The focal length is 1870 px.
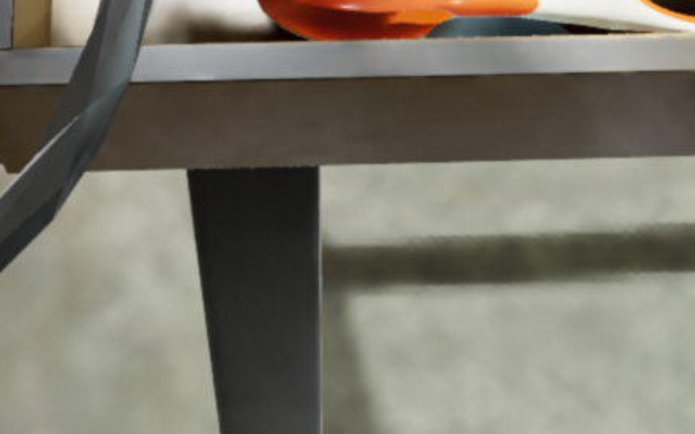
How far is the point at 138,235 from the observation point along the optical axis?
114.5 centimetres

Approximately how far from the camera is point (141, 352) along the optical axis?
3.668 ft

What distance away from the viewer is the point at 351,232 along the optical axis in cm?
114.1

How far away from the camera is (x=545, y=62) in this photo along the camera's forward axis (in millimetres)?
378

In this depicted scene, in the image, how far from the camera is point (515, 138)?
40.8 cm

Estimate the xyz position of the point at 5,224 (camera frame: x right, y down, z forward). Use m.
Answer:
(-0.034, 0.001, 0.188)

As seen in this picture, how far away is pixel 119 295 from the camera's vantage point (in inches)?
44.53

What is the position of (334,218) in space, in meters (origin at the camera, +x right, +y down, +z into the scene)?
(-0.008, 0.001, 1.144)

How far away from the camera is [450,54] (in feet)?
1.242

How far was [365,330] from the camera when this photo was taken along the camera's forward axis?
3.668ft

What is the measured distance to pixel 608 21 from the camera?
40.7 cm
